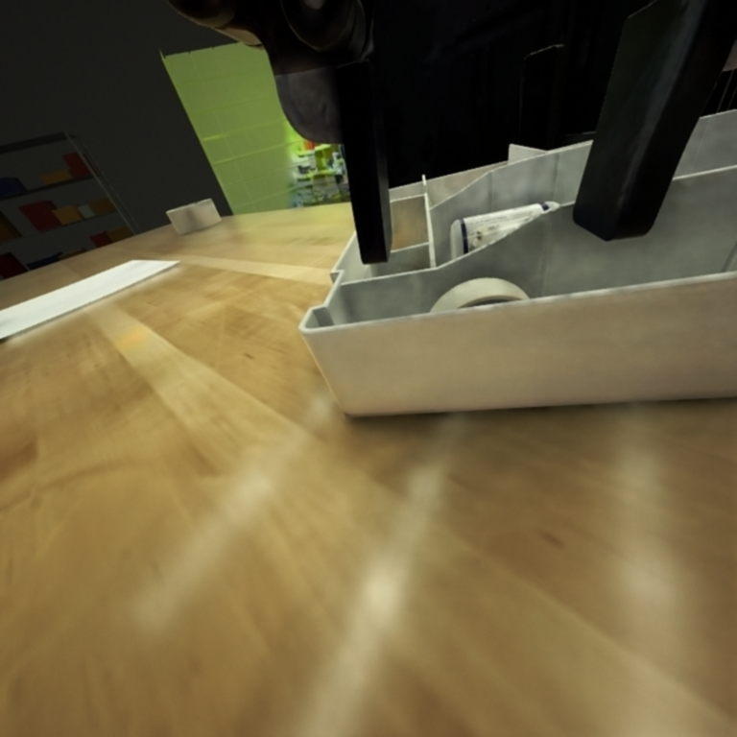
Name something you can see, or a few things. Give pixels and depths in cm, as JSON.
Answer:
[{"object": "white paper sheet", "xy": [113, 275], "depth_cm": 46.4}]

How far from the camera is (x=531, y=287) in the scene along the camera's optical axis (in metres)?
0.097

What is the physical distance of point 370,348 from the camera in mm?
84

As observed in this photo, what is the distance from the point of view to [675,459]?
73 mm

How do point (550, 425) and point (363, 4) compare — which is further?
point (550, 425)

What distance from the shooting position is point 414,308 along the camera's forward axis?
107mm

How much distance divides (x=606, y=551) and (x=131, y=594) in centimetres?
11.7

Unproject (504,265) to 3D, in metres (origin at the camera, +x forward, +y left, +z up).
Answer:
(0.094, -0.044, 0.033)

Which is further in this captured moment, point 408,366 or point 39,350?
point 39,350

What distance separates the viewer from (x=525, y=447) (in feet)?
0.279

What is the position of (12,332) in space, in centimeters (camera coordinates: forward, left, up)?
(31.6, 38.7, 3.9)

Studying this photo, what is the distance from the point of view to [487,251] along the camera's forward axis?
0.301ft

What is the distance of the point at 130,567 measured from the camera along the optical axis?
0.083 metres

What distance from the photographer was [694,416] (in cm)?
8.1

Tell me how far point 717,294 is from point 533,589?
0.074 meters

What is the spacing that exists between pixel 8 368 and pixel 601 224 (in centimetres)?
39.2

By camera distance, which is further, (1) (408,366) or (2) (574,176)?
(2) (574,176)

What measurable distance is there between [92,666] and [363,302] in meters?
0.119
